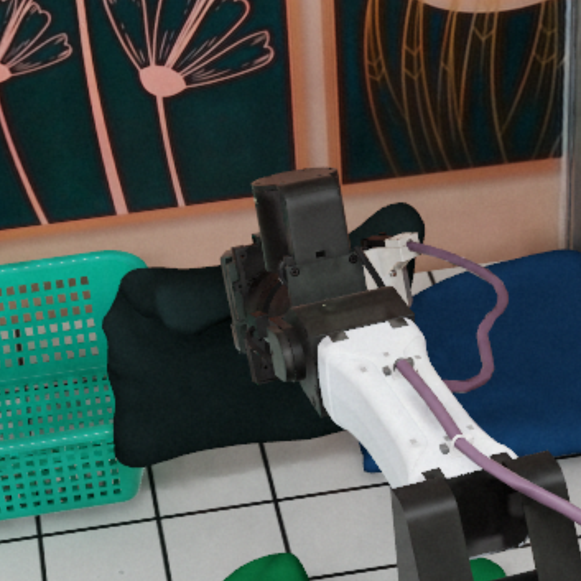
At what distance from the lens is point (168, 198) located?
1.98 metres

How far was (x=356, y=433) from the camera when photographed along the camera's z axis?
127.5 centimetres

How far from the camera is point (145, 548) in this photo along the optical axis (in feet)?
5.81

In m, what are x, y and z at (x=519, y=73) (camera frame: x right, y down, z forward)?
(0.209, -0.199, 1.963)

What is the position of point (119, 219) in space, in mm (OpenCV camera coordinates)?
(-158, -66, 1983)

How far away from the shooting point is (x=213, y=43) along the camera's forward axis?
6.212 ft

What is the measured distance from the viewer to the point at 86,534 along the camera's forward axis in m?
1.79

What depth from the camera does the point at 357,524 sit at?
178.3cm

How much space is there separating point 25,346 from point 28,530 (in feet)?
0.70

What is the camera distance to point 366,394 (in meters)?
1.24

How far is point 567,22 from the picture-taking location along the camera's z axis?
1940mm

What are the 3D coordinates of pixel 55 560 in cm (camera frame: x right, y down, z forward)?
(-19.4, 22.2, 176.6)

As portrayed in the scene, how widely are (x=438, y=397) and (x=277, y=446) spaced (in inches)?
26.00

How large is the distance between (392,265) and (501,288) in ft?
0.38

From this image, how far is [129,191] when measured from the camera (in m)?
1.97

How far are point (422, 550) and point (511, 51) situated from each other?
0.91 m
